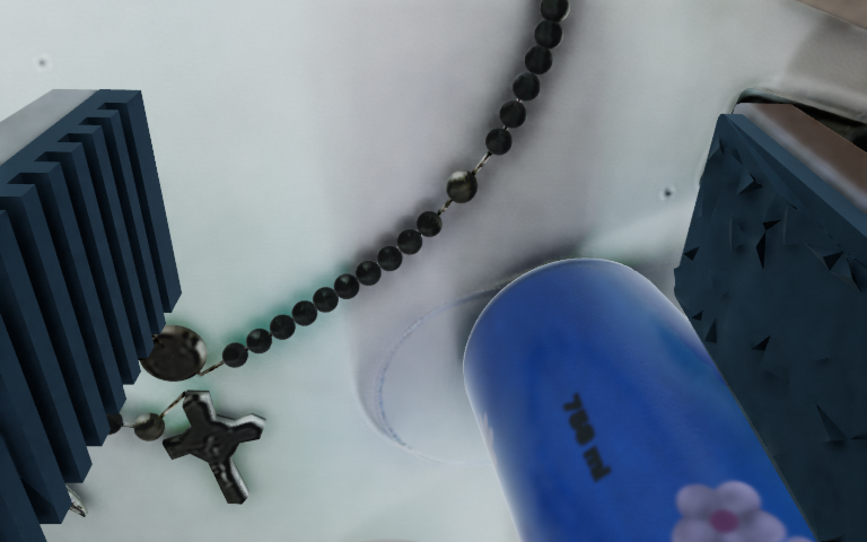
Operator: Find the left/right offset of the black bead rosary at pixel (183, 351) relative to the tips of the gripper. Say it as you would aloud.
Robot: Seven centimetres to the left.
Operator: How far in front of the end effector tip, along its axis, is the black bead rosary at pixel (183, 351)? Say it as you would aloud.
Robot: Nine centimetres.
Operator: In this wrist-cam shot, is the surface at (549, 427) right of the fingers?
Robot: Yes.
Operator: After a 2 centimetres push forward along its pointing axis, is the end effector still shy of the surface at (727, 526)?
Robot: No.
Operator: how far in front of the tool tip is the surface at (549, 427), along the approach
Say it as you would aloud.
Robot: Five centimetres.
Operator: How far do the arm's fingertips sit from the surface at (609, 525)? Say it as you would aloud.
Robot: Nine centimetres.
Operator: Check whether the end effector's approach axis comes within 4 centimetres of the surface at (727, 526).
Robot: No.
